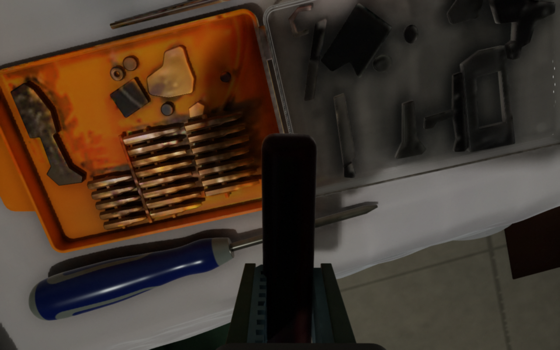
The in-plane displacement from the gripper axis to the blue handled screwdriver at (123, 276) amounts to 7.8cm left and 2.7cm down.
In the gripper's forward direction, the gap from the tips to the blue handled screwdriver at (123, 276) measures 5.5cm.
